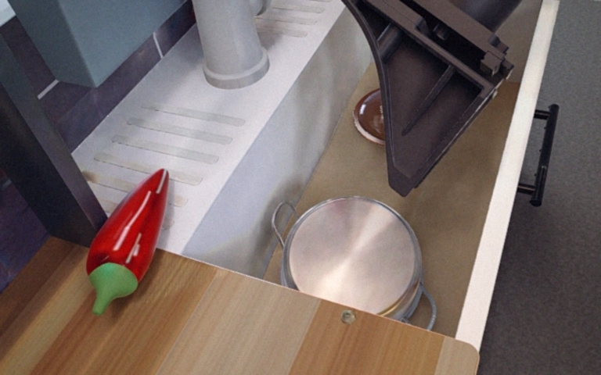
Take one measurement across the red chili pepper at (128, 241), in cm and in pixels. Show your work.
Actual size ≈ 3.0 cm
Edge pixels: (103, 225), (153, 256)
Apparent size = √((153 - 103)² + (256 - 225)²) = 59 px
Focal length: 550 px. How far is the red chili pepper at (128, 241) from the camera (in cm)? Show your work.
Depth = focal length · actual size / apparent size = 550 · 3.0 / 59 = 28.0 cm
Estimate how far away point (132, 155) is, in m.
0.359
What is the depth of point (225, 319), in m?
0.267
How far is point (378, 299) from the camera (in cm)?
33.6
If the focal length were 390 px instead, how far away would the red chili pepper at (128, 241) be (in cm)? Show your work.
Depth = focal length · actual size / apparent size = 390 · 3.0 / 59 = 19.8 cm
